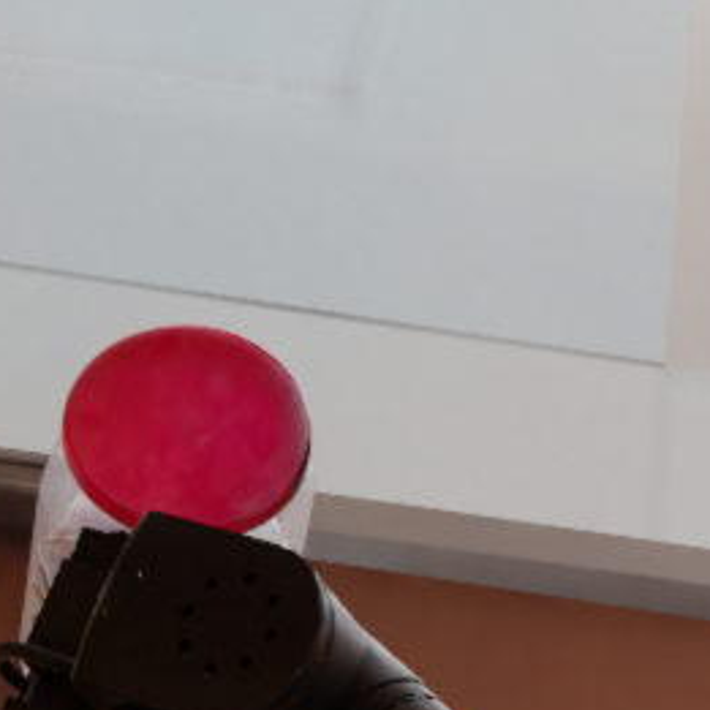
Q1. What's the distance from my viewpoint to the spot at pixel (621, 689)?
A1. roughly 2.52 m

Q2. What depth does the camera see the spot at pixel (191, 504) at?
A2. roughly 2.30 m

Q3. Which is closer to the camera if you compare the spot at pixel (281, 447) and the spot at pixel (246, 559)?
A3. the spot at pixel (246, 559)

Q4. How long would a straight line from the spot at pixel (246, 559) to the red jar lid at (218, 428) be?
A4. roughly 0.33 m

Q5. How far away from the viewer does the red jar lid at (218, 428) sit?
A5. roughly 2.33 m

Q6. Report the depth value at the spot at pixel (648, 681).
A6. roughly 2.52 m

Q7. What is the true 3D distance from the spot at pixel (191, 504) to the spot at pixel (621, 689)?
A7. roughly 0.31 m

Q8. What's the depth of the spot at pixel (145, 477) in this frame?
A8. roughly 2.31 m

